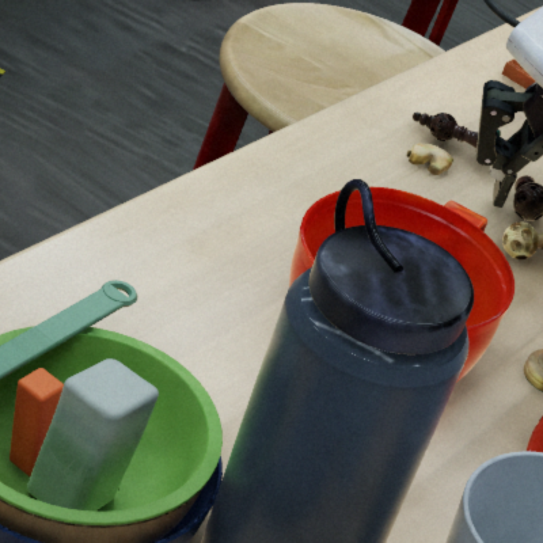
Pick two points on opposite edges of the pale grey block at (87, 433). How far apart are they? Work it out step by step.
Actual span: about 4.6 cm
Opposite edges: (51, 420), (135, 452)
Span in pixels = sqrt((135 - 51)^2 + (452 - 420)^2) = 90 px
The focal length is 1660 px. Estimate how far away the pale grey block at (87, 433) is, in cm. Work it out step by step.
Depth = focal length * actual span / span in pixels = 1660 * 4.6 / 90 = 84.8 cm
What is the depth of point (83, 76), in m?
3.078
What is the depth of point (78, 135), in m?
2.925
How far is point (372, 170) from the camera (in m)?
1.225
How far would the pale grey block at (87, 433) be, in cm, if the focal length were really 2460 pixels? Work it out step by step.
Depth = focal length * actual span / span in pixels = 2460 * 4.6 / 90 = 125.7 cm
